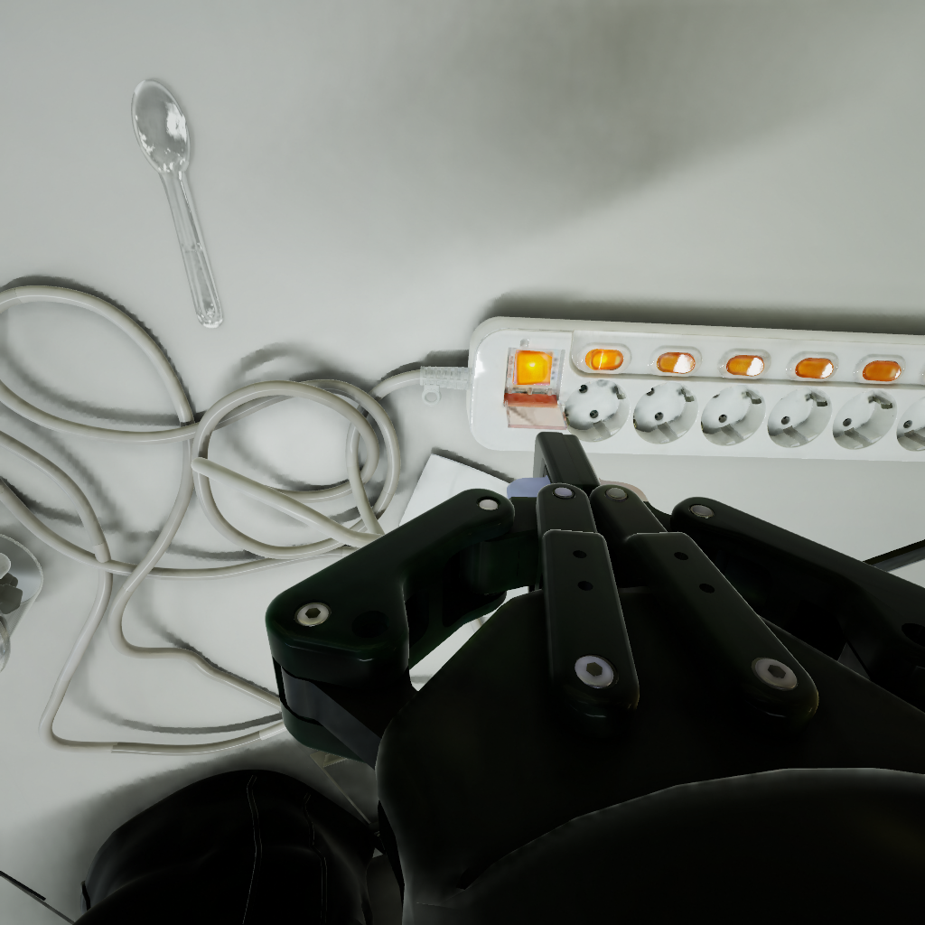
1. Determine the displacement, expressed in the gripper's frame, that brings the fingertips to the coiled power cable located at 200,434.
173 millimeters to the left, 46 millimeters down, 128 millimeters forward
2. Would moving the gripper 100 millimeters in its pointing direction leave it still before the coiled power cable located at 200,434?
yes
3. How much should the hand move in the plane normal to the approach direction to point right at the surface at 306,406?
125 millimeters to the left, 47 millimeters down
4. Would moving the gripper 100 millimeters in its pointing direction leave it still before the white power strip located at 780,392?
yes
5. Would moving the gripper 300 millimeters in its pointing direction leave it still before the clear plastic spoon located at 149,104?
no
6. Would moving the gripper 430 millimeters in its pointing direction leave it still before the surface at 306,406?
no
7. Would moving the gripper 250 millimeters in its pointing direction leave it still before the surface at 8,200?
no
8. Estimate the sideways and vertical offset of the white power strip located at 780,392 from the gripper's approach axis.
161 millimeters to the right, 29 millimeters down
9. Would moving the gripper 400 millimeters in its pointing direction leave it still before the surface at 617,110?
no
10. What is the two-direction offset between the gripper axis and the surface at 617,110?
57 millimeters to the right, 114 millimeters up
